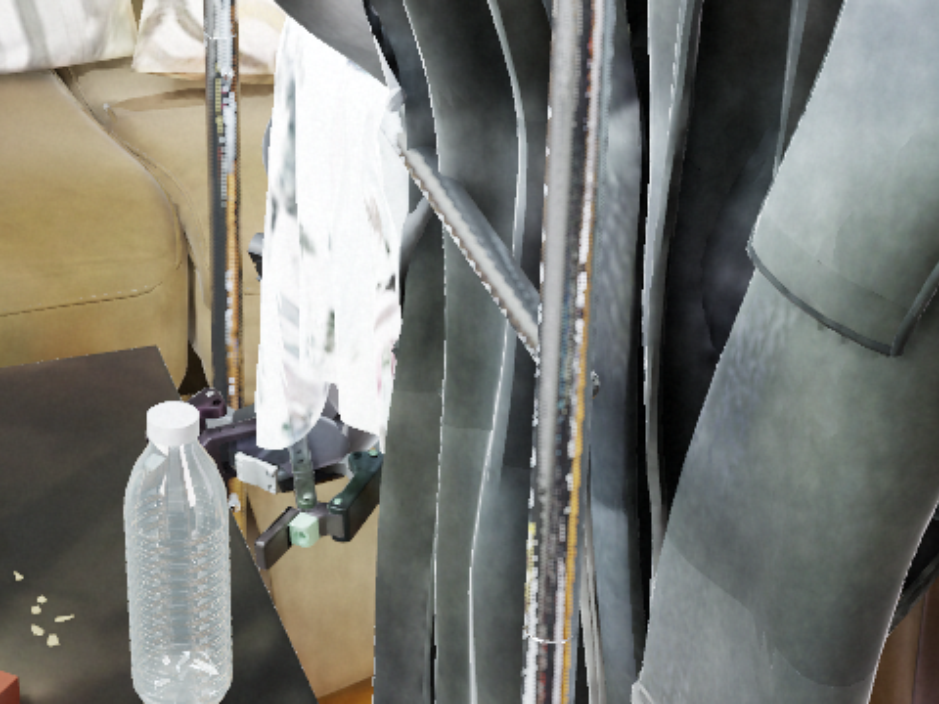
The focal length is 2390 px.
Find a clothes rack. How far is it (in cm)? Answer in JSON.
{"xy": [570, 165], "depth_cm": 91.6}
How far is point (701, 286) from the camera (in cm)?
107.7
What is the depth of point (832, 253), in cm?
94.6
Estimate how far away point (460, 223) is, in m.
1.09
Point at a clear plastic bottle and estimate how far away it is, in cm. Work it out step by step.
Position in the image: (175, 484)
Opposite edges: (127, 573), (228, 570)
Size in pixels = sqrt((228 - 127)^2 + (573 - 570)^2) = 101 px
Real size ≈ 5.9 cm
Distance from the camera = focal length * real size / size in pixels = 2390 * 5.9 / 101 = 139.6 cm
